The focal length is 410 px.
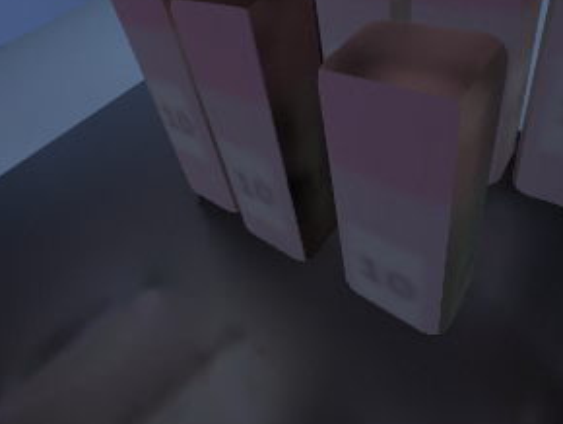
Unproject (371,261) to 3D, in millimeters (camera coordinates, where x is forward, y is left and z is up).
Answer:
(184, -35, -16)

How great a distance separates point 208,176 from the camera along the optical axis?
0.241 m

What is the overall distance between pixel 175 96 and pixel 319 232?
0.101m

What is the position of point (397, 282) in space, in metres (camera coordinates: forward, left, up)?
(0.184, -0.045, -0.024)

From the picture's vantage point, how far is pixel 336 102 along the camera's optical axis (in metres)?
0.127

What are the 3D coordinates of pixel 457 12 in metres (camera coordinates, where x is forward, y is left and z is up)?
(0.176, -0.078, 0.090)

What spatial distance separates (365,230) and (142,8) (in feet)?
0.431

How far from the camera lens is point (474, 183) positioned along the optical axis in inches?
5.40

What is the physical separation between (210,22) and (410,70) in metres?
0.070

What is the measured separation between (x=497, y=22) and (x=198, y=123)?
5.62 inches

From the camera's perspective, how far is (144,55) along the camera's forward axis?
18.9 centimetres

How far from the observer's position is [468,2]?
0.170 m

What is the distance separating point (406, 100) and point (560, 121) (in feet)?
0.404

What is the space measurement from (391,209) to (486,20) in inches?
3.85

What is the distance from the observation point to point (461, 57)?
11.1 centimetres

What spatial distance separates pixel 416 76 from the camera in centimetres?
11.0

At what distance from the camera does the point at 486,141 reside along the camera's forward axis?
13.0 cm

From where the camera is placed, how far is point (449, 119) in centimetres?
10.9
